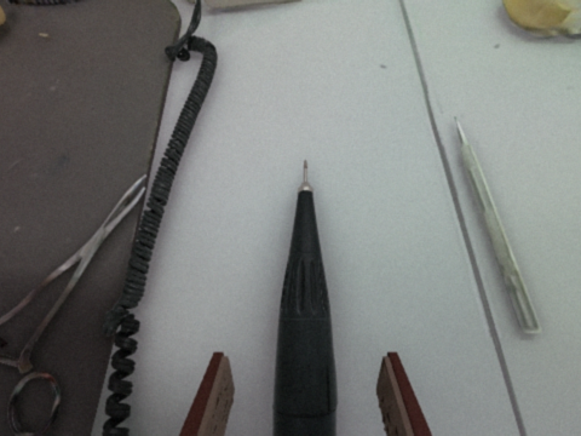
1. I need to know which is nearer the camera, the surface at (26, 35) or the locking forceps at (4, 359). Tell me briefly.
Pretty sure it's the locking forceps at (4, 359).
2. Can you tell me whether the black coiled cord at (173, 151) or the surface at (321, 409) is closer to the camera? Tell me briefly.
It looks like the surface at (321, 409) is nearer.
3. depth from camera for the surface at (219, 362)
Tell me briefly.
About 94 millimetres.
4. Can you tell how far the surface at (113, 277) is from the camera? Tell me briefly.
The camera is 150 millimetres from the surface at (113, 277).
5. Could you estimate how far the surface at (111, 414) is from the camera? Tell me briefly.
Around 121 millimetres.
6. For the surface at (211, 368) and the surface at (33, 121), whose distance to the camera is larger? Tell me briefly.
The more distant is the surface at (33, 121).
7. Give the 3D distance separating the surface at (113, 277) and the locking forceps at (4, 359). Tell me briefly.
Estimated: 56 millimetres.
